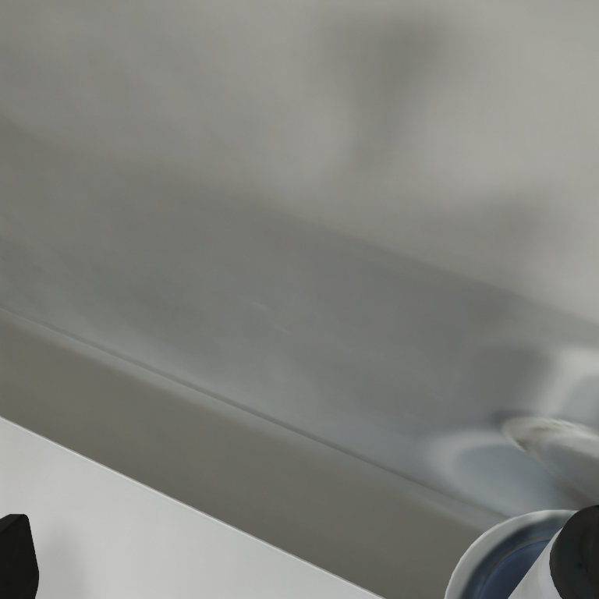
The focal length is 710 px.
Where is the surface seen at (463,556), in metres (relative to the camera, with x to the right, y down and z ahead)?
(0.079, 0.124, 0.344)

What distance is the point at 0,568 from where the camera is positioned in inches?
4.02

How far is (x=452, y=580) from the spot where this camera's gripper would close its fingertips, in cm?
25.2

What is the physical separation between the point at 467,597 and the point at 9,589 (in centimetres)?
27.9

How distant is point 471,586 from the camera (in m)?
0.339

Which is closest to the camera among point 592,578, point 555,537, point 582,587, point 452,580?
point 592,578

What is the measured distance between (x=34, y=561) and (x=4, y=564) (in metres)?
0.012

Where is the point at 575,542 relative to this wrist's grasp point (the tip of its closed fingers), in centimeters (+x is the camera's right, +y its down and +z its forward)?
(8.2, 3.6, 10.4)

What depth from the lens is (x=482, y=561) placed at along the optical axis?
1.136 feet

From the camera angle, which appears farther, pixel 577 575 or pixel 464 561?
pixel 464 561

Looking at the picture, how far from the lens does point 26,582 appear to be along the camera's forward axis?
112 millimetres

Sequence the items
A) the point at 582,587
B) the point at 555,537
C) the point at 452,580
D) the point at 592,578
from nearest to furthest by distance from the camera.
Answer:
the point at 592,578
the point at 582,587
the point at 555,537
the point at 452,580

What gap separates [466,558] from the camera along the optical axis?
0.343m

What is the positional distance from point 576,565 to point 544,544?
0.150 metres

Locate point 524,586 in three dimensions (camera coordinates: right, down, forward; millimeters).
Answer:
(79, 100, 250)

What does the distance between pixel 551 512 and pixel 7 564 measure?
31.4cm

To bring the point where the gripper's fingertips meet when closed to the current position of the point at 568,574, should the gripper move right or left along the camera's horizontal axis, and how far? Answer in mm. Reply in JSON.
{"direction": "right", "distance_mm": 79}

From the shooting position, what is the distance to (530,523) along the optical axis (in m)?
0.357

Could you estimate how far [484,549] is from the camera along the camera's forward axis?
0.348m

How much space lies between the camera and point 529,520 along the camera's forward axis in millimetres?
357

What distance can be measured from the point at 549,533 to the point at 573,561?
15.5 cm

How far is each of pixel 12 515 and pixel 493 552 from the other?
0.957 feet

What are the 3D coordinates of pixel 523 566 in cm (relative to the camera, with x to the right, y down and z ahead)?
(10.8, 12.9, 34.4)

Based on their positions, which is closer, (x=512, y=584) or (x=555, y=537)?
(x=555, y=537)

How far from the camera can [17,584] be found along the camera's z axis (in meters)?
0.108

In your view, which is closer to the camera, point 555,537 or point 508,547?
point 555,537
